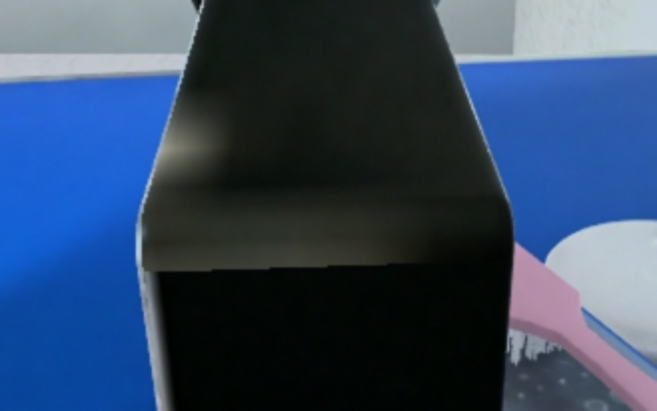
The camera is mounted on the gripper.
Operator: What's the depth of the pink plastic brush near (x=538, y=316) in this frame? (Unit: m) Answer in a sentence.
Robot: The camera sees the pink plastic brush near (x=538, y=316) at a depth of 0.333m.
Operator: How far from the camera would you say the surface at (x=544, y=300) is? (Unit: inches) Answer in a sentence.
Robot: The distance from the camera to the surface at (x=544, y=300) is 13.4in.
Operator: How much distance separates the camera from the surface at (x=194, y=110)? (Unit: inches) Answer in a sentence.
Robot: The distance between the lens and the surface at (x=194, y=110) is 3.3in.
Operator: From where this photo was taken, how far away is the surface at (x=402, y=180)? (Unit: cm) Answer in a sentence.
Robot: From the viewpoint of this photo, the surface at (x=402, y=180) is 7.1cm away.
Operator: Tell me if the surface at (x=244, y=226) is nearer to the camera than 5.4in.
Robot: Yep
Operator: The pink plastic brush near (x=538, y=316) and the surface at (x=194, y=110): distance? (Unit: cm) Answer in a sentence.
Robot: The segment joining the pink plastic brush near (x=538, y=316) and the surface at (x=194, y=110) has a length of 26.5cm.
